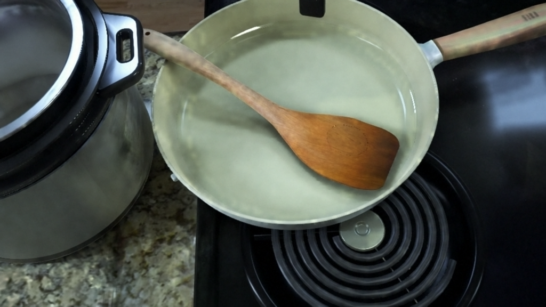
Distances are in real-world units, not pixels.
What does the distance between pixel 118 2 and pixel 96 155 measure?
161.9 cm

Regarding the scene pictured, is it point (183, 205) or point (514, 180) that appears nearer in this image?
point (514, 180)

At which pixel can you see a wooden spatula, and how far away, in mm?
[377,161], 563 mm

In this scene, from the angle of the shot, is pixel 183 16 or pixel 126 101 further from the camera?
pixel 183 16

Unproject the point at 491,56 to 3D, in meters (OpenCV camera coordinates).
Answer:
(0.255, -0.113, 0.654)

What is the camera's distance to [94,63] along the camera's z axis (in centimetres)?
51.4

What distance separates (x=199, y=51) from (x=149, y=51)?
14.7cm

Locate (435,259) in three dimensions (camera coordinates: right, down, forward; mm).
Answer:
(163, 107, 563)

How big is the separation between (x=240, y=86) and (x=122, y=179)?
15.5cm

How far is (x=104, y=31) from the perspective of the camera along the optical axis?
514mm

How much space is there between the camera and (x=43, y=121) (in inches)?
19.01

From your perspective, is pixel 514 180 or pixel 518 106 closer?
pixel 514 180

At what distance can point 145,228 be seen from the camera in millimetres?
632

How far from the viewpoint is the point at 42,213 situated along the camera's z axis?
51.9 cm

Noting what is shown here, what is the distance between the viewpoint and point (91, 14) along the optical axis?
1.722 ft

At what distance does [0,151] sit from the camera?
0.475m

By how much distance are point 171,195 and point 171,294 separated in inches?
4.54

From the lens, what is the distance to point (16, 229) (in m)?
0.527
